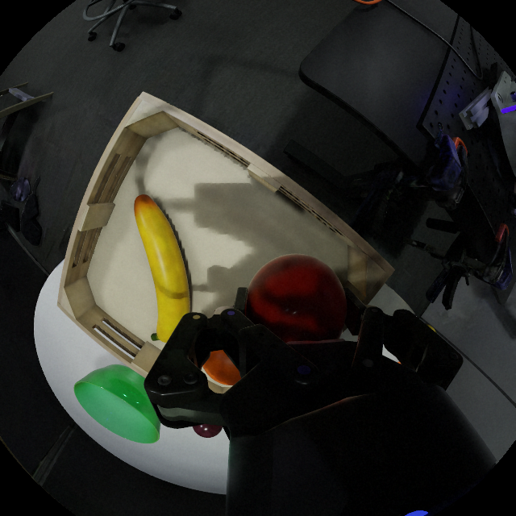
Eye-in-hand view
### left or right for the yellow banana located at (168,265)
Left

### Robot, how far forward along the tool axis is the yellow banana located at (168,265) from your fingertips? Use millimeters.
About 33 mm

